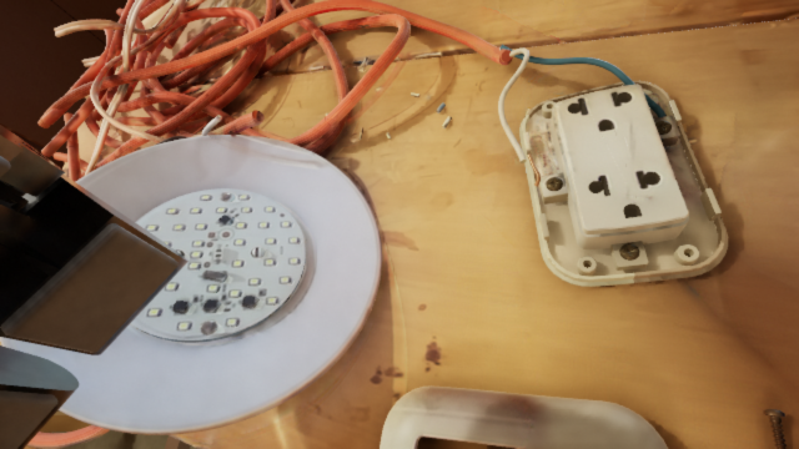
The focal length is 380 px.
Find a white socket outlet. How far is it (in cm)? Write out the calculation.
Pixel: (627, 157)
Opposite edges: (605, 86), (641, 282)
Span in the image = sqrt((641 - 605)^2 + (282 - 86)^2) = 199 px
Physical span: about 8.4 cm
Distance = focal length * physical span / span in the image = 380 * 8.4 / 199 = 16.0 cm
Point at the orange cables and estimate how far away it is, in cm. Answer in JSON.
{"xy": [70, 130], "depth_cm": 29.3}
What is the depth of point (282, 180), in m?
0.21
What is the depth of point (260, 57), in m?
0.28
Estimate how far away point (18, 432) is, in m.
0.08
